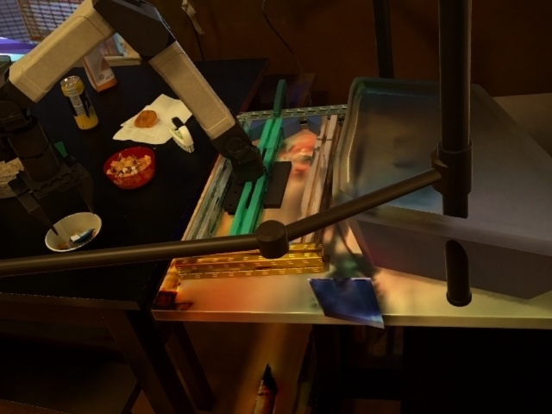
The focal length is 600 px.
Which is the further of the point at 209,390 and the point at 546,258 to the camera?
the point at 209,390

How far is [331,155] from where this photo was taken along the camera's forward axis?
1240mm

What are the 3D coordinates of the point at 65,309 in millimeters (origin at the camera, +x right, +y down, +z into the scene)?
(-423, 205, 1211)

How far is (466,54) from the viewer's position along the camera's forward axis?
0.666 metres

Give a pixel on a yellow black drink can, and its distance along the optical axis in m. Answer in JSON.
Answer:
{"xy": [78, 95], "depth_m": 1.583}

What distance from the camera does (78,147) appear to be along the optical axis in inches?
62.71

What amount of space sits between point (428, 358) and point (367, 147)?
2.455 ft

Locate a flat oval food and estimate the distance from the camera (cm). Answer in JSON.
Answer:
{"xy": [143, 120], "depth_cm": 161.3}

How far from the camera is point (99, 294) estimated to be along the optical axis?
1.147 m

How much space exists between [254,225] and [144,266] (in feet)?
0.793

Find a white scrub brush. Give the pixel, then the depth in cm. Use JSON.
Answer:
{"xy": [184, 134], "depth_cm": 144.4}

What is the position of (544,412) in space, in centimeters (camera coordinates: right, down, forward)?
(59.7, 45.7, 134.2)

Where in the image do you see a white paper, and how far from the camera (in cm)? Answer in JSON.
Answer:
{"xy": [172, 107], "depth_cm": 166.0}

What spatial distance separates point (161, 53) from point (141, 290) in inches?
17.25

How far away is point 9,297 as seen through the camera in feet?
3.948

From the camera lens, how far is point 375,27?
1250mm

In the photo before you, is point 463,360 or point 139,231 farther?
point 463,360

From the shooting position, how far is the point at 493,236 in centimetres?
77.1

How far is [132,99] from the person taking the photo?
68.89 inches

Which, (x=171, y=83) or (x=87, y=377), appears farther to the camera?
(x=87, y=377)

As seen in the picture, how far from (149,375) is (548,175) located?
2.924 feet
